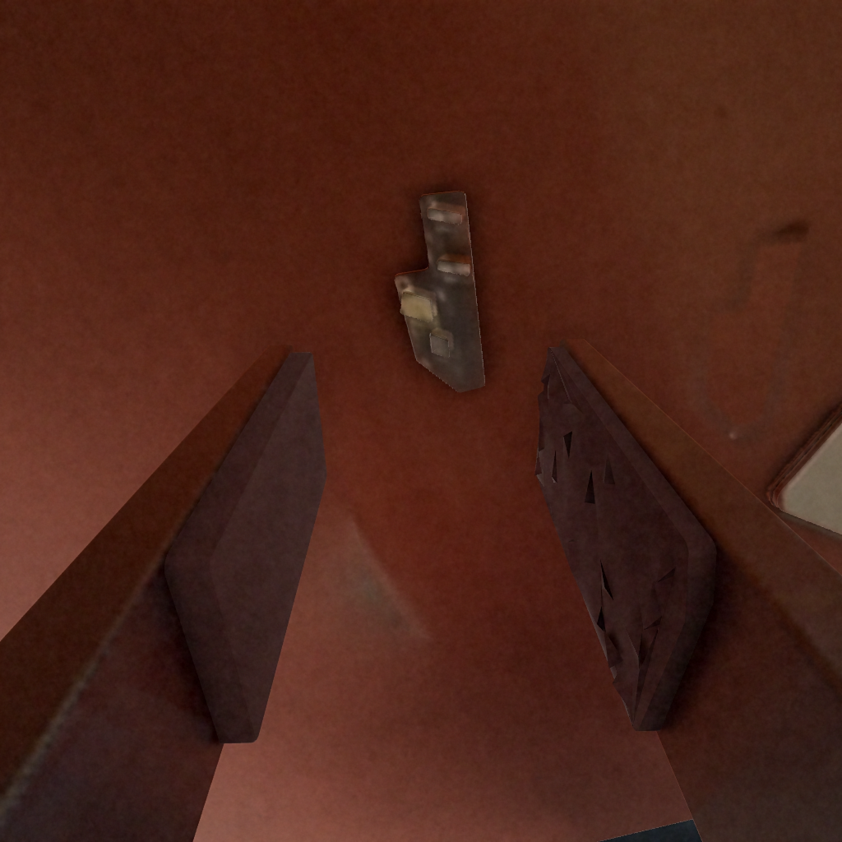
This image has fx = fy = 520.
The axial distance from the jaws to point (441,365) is 0.038 meters.
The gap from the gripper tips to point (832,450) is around 0.110 meters.
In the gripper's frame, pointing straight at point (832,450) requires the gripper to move down.
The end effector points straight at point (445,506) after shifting 0.006 meters right and 0.047 meters down.
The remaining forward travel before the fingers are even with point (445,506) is 0.040 meters.
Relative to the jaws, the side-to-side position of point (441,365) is 0.004 meters right.
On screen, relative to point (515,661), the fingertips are higher.
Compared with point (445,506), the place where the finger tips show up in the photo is higher.
